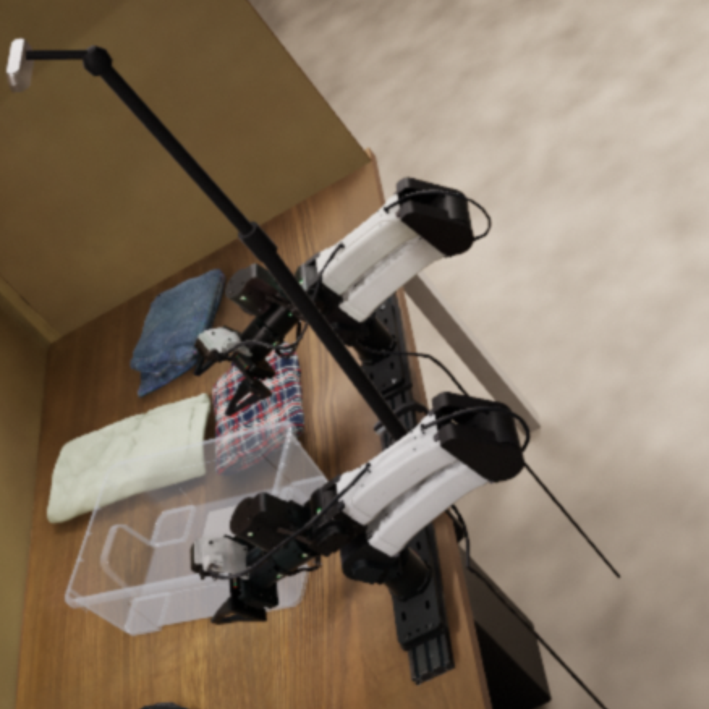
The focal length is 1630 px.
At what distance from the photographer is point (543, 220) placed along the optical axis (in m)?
3.967

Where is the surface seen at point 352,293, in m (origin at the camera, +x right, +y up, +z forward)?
(-0.004, 0.097, 2.616)

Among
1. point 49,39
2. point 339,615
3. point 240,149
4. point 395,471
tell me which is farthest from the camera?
point 240,149

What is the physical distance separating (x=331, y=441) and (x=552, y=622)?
74.4 cm

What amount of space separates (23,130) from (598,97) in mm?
1673

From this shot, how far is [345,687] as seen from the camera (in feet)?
7.731

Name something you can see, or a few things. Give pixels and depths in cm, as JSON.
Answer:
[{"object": "blue folded cloth", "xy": [167, 360], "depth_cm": 304.4}]

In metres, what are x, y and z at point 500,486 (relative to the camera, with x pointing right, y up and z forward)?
(0.314, -0.282, 3.493)

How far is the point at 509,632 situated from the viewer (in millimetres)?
3039

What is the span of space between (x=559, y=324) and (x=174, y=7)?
1.249 m

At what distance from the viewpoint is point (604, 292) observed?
12.101ft

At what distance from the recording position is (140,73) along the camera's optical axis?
2986 millimetres

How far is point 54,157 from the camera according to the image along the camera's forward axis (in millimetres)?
3093

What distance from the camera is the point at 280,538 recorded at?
7.340ft

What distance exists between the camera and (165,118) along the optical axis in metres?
3.055

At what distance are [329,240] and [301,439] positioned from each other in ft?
1.575

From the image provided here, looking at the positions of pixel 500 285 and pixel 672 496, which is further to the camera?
pixel 500 285

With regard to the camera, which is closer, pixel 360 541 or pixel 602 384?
pixel 360 541
